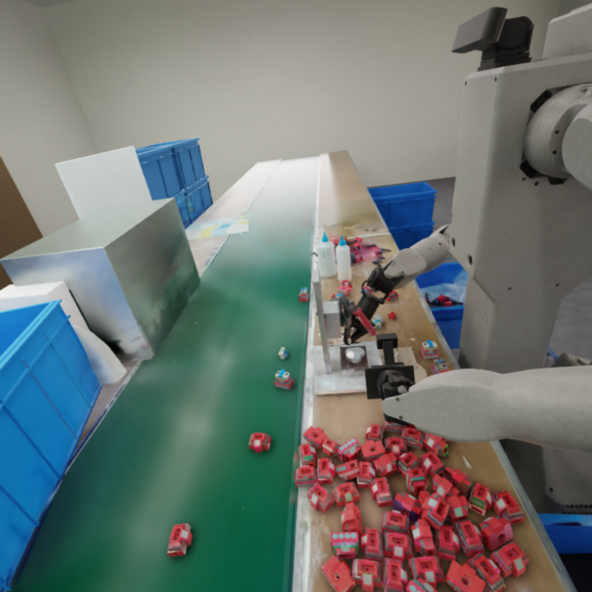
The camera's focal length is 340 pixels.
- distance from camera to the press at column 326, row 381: 93.8 cm
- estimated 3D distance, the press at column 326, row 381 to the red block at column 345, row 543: 40.6 cm
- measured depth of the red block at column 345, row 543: 57.5 cm
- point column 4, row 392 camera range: 69.6 cm
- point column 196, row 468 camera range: 78.4 cm
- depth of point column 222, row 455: 80.6 cm
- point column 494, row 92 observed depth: 62.5 cm
